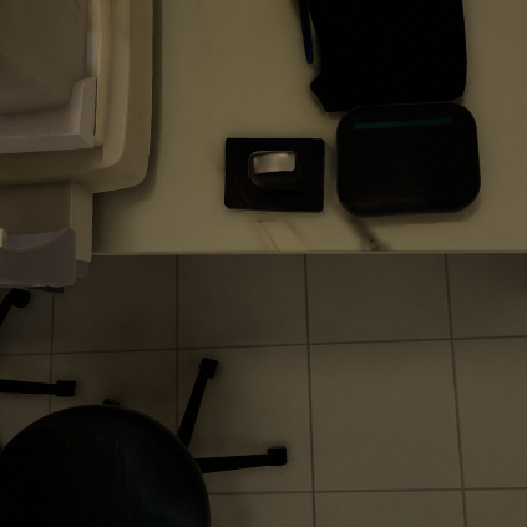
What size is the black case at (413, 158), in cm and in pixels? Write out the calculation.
Physical size ≈ 16.6 cm
Edges: (336, 163), (479, 155)
Size in the image = √((479 - 336)² + (163 - 155)²) = 143 px
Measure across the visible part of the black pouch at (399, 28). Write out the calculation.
Physical size ≈ 18.9 cm
Edges: (316, 36), (464, 23)
Size in the image = √((464 - 316)² + (36 - 23)²) = 149 px
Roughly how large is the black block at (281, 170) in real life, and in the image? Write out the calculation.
Physical size ≈ 6.3 cm
Edges: (248, 170), (301, 170)
Size in the image = 301 - 248 = 53 px
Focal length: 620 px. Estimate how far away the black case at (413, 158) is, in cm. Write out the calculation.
Depth = focal length × physical size / size in the image = 620 × 16.6 / 143 = 72.0 cm
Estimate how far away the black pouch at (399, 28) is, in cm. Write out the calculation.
Depth = focal length × physical size / size in the image = 620 × 18.9 / 149 = 78.6 cm
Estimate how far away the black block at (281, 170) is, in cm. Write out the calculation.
Depth = focal length × physical size / size in the image = 620 × 6.3 / 53 = 73.7 cm
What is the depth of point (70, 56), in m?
0.65
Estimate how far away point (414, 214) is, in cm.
75.4
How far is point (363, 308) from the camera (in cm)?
156.9
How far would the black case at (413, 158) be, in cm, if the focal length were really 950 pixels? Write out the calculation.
Depth = focal length × physical size / size in the image = 950 × 16.6 / 143 = 110.3 cm
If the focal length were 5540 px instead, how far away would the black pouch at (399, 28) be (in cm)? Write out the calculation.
Depth = focal length × physical size / size in the image = 5540 × 18.9 / 149 = 702.7 cm
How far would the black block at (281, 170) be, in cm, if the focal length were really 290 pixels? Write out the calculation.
Depth = focal length × physical size / size in the image = 290 × 6.3 / 53 = 34.5 cm
